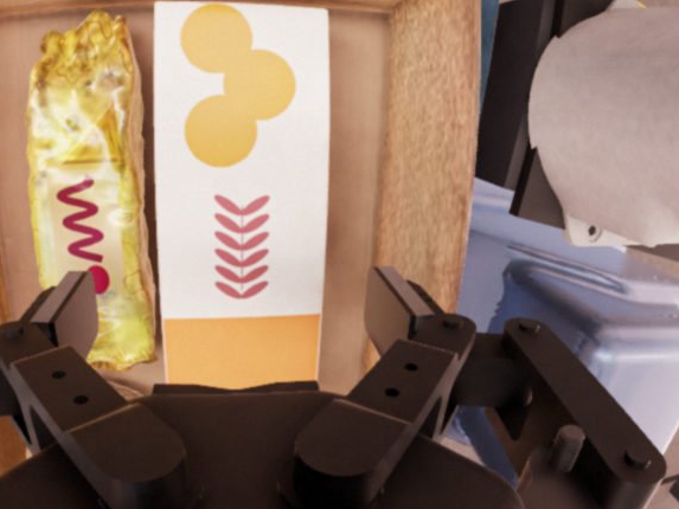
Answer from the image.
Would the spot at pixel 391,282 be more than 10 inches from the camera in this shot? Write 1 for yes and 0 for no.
0
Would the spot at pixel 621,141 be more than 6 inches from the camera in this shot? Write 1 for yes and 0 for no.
1
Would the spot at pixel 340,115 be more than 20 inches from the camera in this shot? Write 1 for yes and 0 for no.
0
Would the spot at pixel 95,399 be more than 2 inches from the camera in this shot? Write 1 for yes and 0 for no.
1
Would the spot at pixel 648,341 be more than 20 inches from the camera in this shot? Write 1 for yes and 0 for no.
0
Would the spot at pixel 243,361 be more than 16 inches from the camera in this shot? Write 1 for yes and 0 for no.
0
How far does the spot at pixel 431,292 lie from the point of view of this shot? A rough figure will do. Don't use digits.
Nine inches.
